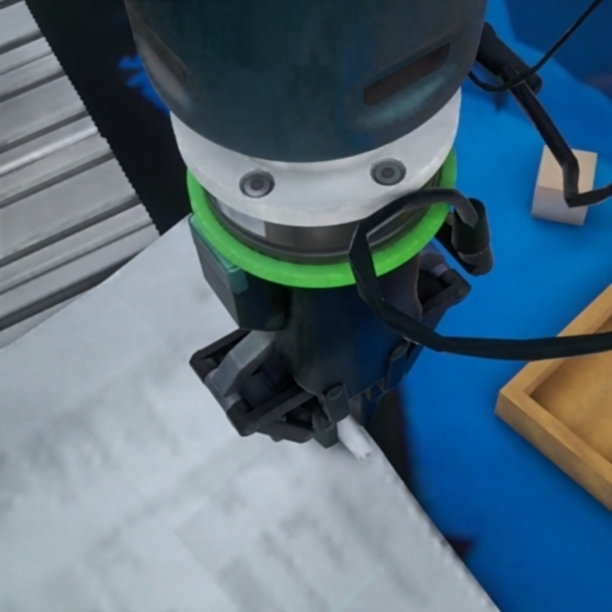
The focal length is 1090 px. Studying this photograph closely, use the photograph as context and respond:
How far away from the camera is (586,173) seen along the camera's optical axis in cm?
60.7

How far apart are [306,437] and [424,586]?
0.09 m

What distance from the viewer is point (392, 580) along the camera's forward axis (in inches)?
19.89

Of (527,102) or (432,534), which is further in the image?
(432,534)

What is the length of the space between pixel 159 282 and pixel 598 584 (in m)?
0.28

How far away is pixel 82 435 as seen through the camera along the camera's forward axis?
0.57 metres

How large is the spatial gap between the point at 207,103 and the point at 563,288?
1.210 feet

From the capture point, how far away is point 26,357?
0.59 metres

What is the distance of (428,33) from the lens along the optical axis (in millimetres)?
258

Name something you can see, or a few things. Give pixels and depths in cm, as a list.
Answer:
- wooden tray wall [559,435]: 53.2 cm

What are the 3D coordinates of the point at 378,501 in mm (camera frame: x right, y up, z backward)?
(34, -94, -520)

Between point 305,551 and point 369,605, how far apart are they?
0.04m

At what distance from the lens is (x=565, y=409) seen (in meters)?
0.56

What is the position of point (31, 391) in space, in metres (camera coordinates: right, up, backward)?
(-0.147, -0.046, -0.584)

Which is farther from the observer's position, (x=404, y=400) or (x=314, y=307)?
(x=404, y=400)

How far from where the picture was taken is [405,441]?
1.842ft

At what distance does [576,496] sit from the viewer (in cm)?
54.2

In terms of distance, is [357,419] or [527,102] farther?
[357,419]
